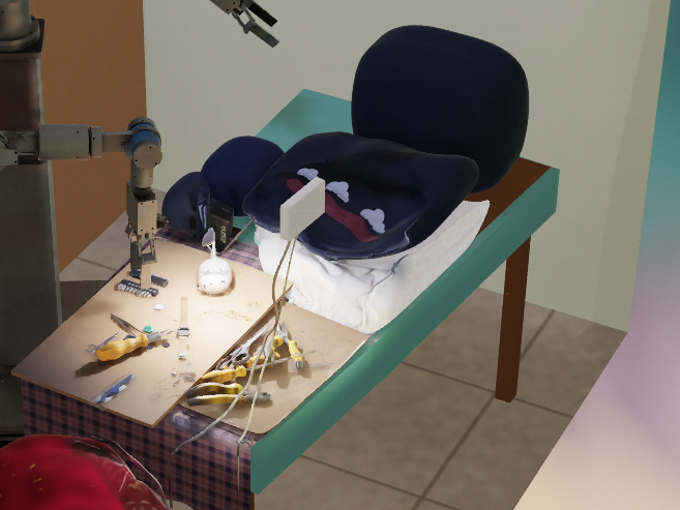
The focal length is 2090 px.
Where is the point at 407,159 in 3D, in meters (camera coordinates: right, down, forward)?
(0.146, -0.207, 4.540)

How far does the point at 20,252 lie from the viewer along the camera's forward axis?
15.219 feet

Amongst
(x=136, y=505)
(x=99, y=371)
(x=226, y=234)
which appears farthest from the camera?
(x=226, y=234)

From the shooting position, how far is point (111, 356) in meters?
4.197

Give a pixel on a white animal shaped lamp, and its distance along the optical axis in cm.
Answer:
[215, 276], 438.7 cm

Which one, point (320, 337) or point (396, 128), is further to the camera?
point (396, 128)

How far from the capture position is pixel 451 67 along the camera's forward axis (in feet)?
15.131

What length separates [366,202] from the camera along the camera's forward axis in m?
4.476

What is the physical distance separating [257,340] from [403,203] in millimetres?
443

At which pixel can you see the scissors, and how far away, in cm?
[234, 358], 420.8 cm

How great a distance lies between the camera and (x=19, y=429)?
183.63 inches

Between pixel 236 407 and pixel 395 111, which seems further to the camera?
pixel 395 111

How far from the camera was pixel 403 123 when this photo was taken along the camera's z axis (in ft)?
15.330

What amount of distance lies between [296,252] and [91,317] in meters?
0.452

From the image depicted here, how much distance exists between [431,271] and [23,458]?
97.9cm

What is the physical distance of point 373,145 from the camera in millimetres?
4632

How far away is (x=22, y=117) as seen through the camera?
14.597 ft

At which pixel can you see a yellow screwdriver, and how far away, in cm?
[127, 347], 421.6 cm

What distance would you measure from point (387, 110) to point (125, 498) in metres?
1.209

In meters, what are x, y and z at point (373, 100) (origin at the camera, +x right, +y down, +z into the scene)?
(0.074, -0.346, 4.693)
